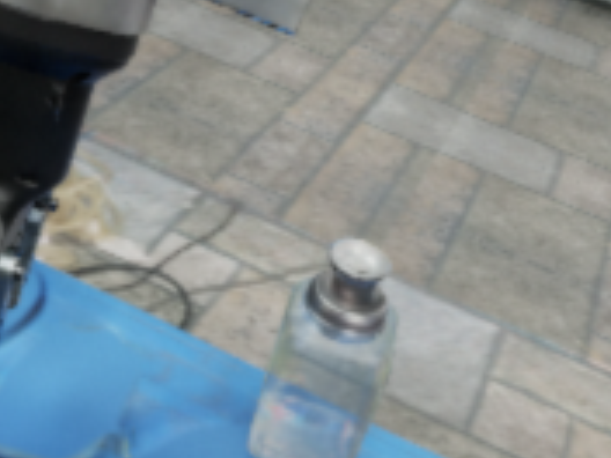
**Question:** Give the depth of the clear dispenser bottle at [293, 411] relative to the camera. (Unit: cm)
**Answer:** Estimated at 47 cm.

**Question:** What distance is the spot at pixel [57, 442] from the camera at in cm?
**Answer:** It's roughly 47 cm from the lens.

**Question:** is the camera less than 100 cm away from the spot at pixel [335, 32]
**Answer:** nope

